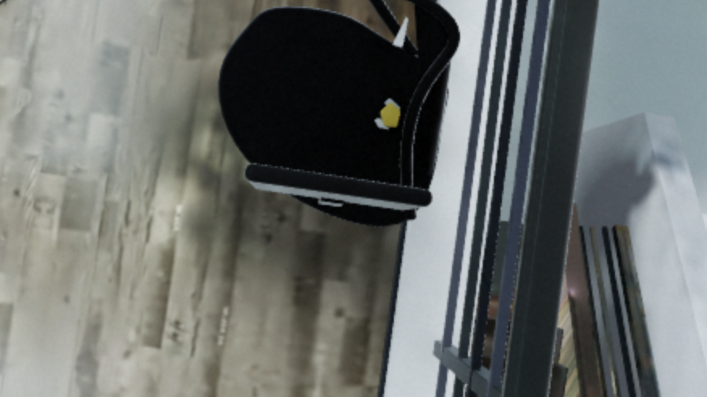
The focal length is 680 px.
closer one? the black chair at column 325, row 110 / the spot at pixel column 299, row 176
the spot at pixel column 299, row 176
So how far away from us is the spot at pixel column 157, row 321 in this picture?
2.32 m
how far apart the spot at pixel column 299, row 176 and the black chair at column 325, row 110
0.47 m
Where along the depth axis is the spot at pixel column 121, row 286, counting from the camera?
2.31 m
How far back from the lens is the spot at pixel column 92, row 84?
2.33 m
